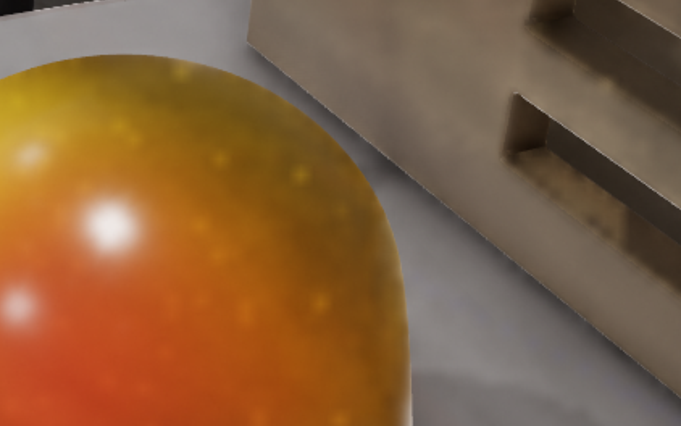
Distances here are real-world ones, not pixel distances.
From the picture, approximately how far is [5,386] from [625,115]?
0.356ft

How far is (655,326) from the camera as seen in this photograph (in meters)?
0.217

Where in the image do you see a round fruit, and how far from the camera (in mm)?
[115,357], 125 mm

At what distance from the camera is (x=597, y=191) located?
231 mm

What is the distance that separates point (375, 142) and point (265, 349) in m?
0.133

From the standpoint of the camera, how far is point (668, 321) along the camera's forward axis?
0.704 ft

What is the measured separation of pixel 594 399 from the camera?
0.705 ft

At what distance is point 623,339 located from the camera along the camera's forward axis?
8.75 inches

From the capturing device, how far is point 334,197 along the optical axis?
13.9 centimetres

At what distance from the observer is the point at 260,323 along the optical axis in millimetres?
128

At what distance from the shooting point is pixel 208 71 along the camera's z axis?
5.78 inches

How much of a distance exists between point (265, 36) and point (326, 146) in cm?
13.6

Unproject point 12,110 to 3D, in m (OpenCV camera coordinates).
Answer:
(-0.027, -0.008, 0.139)

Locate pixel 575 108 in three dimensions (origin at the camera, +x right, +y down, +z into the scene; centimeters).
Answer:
(3.0, -1.3, 22.0)
